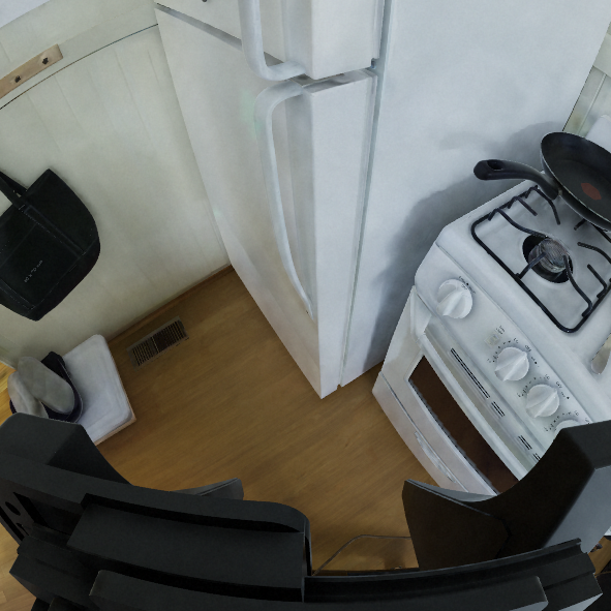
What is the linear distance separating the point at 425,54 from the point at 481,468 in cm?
81.6

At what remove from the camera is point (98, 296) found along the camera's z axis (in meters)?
1.275

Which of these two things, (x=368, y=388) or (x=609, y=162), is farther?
(x=368, y=388)

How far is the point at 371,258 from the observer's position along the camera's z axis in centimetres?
64.6

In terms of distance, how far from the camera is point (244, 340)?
1.464 meters

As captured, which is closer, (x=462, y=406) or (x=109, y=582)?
(x=109, y=582)

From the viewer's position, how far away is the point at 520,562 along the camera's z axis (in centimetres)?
3.3

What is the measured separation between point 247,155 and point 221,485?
22.06 inches

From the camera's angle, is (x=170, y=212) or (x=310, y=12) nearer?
(x=310, y=12)

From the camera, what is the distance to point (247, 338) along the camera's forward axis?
146.7 cm

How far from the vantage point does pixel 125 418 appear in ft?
3.826

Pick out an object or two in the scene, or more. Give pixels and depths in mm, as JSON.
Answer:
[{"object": "black frying pan", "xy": [609, 195], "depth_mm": 506}, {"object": "stove grate", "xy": [512, 274], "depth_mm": 460}, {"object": "black tote bag", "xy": [24, 243], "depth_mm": 817}]

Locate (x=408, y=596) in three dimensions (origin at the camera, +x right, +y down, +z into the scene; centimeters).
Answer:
(1.1, 3.4, 3.1)

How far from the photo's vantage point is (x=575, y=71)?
485 millimetres

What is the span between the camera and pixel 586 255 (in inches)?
19.79

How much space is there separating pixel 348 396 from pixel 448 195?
0.895 m

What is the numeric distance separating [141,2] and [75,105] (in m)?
0.316

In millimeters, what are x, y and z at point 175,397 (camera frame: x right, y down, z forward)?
(-527, 365, 1365)
